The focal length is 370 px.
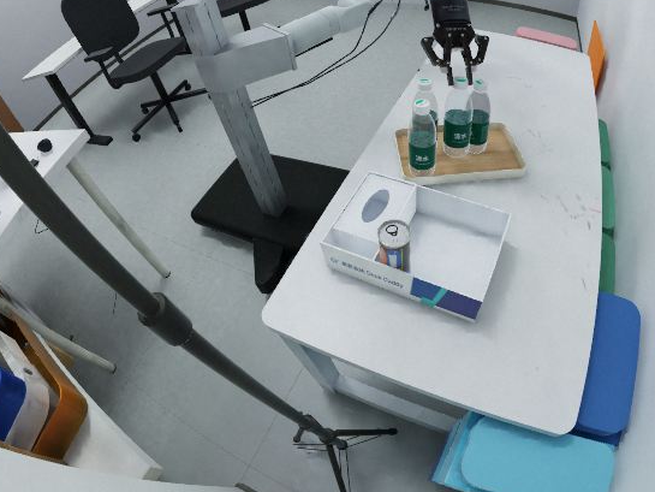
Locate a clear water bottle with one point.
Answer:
[417, 134]

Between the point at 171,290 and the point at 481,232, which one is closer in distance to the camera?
the point at 481,232

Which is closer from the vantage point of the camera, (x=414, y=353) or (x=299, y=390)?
(x=414, y=353)

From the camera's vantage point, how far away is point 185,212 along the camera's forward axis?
66.96 inches

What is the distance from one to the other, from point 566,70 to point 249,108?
3.597 feet

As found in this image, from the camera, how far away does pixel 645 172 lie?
71.4cm

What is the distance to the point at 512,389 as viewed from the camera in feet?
1.706

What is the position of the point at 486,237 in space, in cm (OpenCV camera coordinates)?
(31.4, -1.7, 69.4)

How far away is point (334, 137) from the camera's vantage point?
181.3cm

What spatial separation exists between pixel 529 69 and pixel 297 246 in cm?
103.0

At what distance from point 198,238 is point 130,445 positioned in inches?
40.95

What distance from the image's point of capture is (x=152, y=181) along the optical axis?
6.296ft

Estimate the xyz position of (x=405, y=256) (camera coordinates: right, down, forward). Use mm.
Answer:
(126, 17, 592)

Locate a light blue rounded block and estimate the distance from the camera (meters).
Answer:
[577, 479], 0.432 meters

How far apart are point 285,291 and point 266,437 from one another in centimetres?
61.0

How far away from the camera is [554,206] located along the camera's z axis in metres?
0.709

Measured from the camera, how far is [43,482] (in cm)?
30.0

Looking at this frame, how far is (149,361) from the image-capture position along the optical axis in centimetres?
126.5

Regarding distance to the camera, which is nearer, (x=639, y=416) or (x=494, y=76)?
(x=639, y=416)
